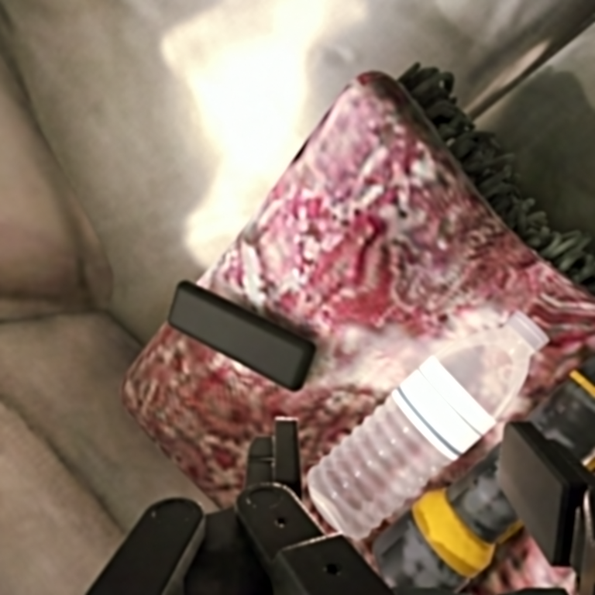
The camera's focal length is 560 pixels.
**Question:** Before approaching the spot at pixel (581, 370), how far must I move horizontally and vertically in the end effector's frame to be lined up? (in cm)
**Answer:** right 15.8 cm, down 4.7 cm

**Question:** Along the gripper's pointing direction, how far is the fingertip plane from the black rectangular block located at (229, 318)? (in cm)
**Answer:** roughly 24.1 cm

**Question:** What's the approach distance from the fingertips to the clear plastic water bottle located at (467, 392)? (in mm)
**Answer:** roughly 190 mm

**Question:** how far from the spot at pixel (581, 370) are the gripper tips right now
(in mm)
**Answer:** roughly 252 mm

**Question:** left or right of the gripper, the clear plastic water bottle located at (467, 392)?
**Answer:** right

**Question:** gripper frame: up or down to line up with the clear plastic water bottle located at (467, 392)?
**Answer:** down

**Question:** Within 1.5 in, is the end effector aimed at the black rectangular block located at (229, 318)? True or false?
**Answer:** false

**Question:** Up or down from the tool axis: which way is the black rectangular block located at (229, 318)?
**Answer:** down

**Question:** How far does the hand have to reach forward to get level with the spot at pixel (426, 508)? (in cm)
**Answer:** roughly 19.2 cm

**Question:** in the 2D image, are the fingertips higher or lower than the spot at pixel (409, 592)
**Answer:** higher

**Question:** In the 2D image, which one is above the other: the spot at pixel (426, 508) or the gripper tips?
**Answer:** the gripper tips

